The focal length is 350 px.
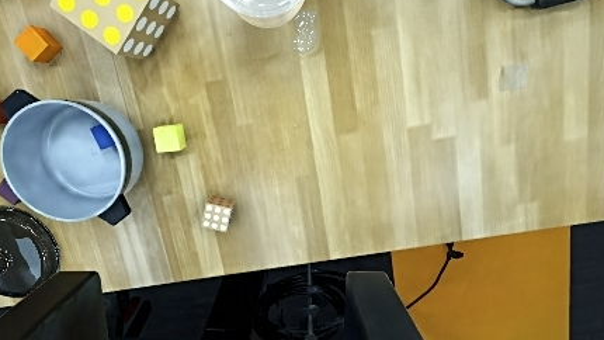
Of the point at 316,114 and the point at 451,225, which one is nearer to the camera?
the point at 316,114

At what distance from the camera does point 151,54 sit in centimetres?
37.3

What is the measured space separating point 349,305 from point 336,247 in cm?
38.1

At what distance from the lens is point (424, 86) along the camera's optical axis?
1.296 feet

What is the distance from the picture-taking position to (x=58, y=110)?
372mm

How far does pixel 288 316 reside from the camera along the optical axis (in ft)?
4.268

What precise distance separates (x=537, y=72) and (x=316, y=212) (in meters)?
0.286

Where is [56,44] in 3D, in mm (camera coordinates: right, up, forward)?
(-262, 134, 359)

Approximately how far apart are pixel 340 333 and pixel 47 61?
1280mm

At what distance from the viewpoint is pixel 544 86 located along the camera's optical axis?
401 mm

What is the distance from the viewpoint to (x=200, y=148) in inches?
15.73

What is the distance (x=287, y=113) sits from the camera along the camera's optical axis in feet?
1.296

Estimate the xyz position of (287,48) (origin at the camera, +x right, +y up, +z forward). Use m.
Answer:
(-0.017, 0.131, 0.379)

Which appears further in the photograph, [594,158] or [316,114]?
[594,158]

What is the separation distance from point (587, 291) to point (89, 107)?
1658mm

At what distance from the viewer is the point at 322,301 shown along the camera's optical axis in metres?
0.504

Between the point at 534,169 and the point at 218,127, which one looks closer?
the point at 218,127

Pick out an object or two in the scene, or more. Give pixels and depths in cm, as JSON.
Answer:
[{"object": "yellow cube", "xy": [166, 136], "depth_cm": 36.9}, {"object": "grey container", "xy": [66, 163], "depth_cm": 39.3}, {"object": "large wooden cube", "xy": [113, 3], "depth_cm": 29.7}, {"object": "small puzzle cube", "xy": [214, 219], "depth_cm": 38.9}]
